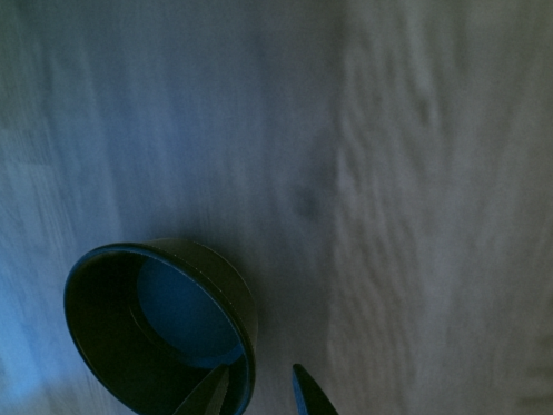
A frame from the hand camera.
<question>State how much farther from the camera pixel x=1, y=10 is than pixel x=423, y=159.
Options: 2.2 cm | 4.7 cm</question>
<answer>4.7 cm</answer>
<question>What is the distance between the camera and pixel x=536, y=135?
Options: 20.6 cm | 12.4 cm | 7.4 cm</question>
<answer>12.4 cm</answer>
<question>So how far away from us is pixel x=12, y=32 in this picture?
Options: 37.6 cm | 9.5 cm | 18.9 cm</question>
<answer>18.9 cm</answer>
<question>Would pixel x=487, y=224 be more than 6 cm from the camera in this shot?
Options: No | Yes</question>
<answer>Yes</answer>
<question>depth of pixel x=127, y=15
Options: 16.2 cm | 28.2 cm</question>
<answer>16.2 cm</answer>
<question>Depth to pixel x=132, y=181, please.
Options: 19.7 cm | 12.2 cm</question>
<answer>19.7 cm</answer>
